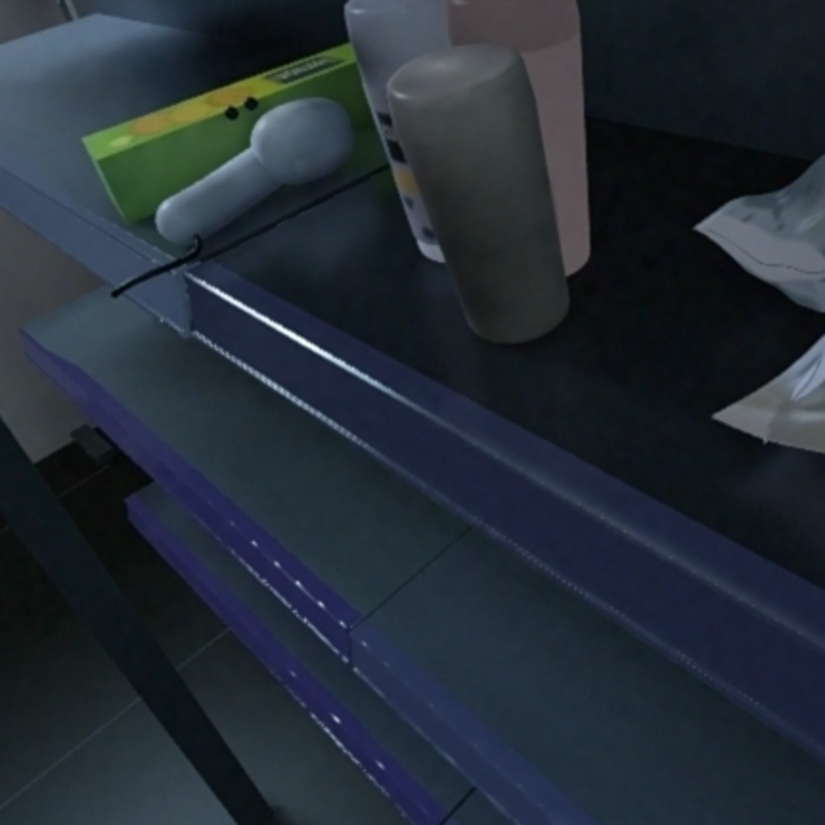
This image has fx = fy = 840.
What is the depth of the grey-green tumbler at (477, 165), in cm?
38.4
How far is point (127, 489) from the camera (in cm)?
171.2
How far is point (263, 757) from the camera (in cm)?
119.6
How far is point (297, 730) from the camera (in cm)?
122.2
